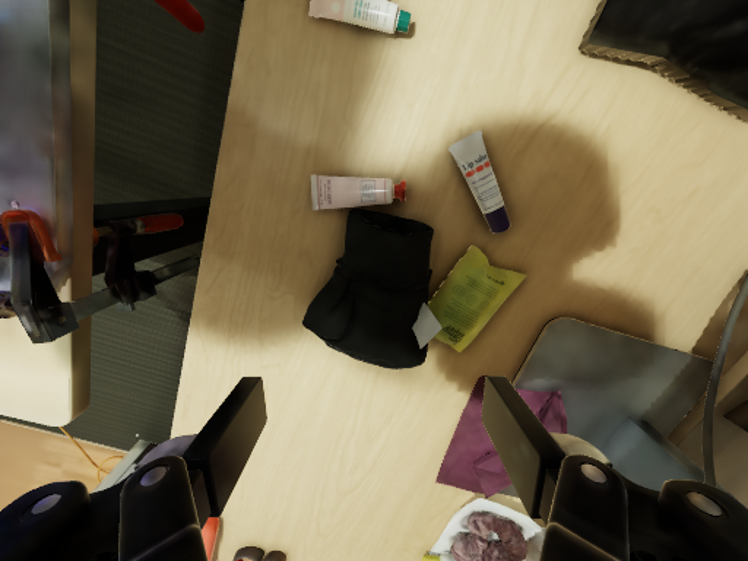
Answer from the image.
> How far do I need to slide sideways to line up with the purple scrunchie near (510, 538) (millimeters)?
177 mm right
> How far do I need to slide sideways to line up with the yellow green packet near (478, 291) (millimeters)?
95 mm right
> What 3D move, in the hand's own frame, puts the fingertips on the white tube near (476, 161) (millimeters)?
83 mm right, 111 mm up and 131 mm forward
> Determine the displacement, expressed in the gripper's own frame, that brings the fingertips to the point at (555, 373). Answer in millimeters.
192 mm right, 94 mm down and 151 mm forward
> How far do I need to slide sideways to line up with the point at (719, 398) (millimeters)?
373 mm right
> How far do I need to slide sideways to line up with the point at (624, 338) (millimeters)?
252 mm right
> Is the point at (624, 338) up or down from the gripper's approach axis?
down
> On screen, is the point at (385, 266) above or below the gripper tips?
above
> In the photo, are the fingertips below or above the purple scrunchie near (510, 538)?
above
